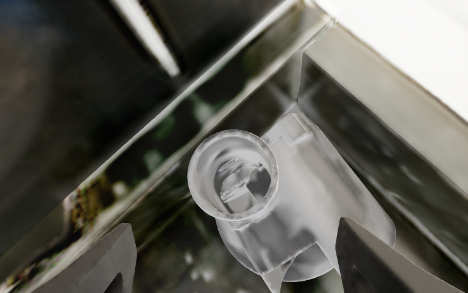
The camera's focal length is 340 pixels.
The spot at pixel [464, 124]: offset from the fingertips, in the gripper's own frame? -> 10.6 cm right, then 1.1 cm up, then 5.7 cm forward
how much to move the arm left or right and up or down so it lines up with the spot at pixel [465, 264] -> 14.9 cm right, then 9.5 cm down
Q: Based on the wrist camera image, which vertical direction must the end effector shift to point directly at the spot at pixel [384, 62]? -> up
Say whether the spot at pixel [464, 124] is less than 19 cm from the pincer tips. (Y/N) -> Y
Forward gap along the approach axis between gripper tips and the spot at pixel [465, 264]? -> 6.7 cm
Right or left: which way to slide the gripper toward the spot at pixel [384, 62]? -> right
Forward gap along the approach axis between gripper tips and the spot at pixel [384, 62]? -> 8.5 cm
